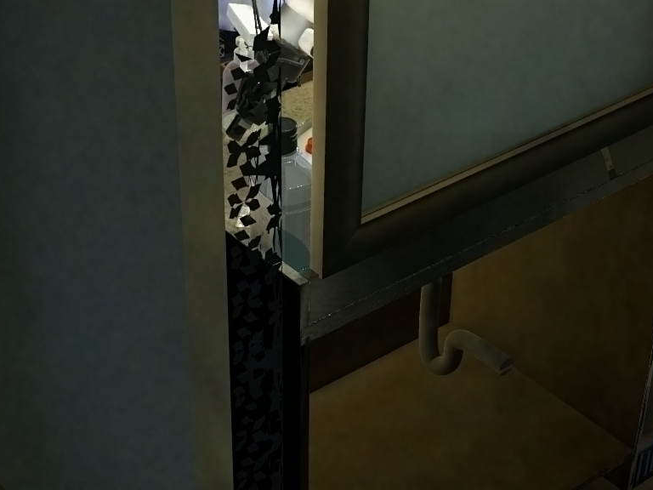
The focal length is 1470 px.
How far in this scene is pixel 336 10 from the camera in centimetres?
182.5

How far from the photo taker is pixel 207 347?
2.05 m

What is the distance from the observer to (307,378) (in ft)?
7.03

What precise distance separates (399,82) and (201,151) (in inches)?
11.79

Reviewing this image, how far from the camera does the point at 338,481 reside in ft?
9.30

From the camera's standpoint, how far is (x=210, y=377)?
2.08m

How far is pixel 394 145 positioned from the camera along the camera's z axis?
6.684 feet

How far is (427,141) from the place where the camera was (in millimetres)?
2081

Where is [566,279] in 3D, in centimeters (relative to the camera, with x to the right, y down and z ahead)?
(47.1, 6.8, 289.8)

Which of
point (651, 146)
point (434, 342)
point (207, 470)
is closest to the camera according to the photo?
point (207, 470)

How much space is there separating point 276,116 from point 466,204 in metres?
0.44

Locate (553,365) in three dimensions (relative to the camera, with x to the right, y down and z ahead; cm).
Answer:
(46.4, 24.7, 302.7)

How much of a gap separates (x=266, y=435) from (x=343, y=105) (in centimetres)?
52.3

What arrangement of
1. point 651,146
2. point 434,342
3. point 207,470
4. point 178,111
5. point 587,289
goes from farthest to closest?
point 587,289, point 434,342, point 651,146, point 207,470, point 178,111

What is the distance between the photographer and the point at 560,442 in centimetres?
293.7

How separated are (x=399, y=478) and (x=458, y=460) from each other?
0.13m

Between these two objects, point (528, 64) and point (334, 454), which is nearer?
point (528, 64)

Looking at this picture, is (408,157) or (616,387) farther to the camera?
(616,387)

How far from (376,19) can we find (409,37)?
0.07 metres

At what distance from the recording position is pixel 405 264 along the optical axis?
217.2 cm

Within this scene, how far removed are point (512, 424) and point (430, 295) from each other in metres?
0.54

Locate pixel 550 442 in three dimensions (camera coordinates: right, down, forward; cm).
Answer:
(44.5, 39.3, 293.6)

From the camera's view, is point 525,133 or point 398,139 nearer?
point 398,139
